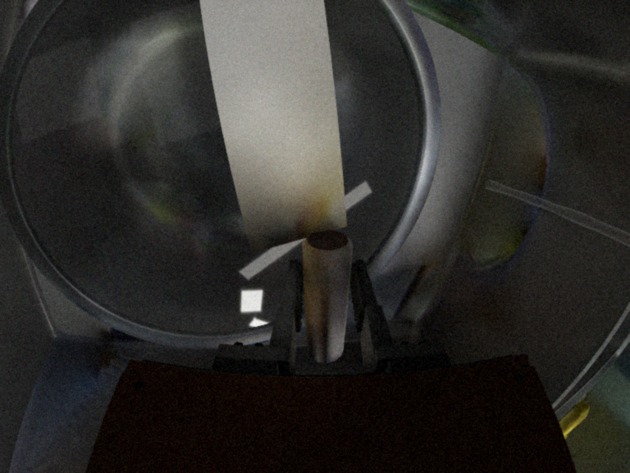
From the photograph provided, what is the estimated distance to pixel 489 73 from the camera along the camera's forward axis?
25.0 cm

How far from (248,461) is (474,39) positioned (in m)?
0.363

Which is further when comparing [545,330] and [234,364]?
[545,330]

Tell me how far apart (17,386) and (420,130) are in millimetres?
433

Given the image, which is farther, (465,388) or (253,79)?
(253,79)

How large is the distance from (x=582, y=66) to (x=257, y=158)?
1.006 feet

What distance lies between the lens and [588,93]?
163 millimetres

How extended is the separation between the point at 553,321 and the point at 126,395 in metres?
0.323

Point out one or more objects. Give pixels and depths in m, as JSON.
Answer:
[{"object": "cleaver", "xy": [301, 155], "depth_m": 0.138}]

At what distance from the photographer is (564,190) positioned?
204 mm

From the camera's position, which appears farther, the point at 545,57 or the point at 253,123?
the point at 545,57

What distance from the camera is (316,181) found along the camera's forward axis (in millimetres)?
147

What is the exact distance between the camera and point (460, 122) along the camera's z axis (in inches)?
10.72

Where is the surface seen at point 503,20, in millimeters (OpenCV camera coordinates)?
(165, -188, 170)

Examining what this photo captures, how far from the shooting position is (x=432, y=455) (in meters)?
0.063

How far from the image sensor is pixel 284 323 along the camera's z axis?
0.391 ft

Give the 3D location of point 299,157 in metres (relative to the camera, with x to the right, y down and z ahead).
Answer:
(-0.007, -0.038, 0.138)

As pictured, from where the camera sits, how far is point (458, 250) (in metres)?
0.346
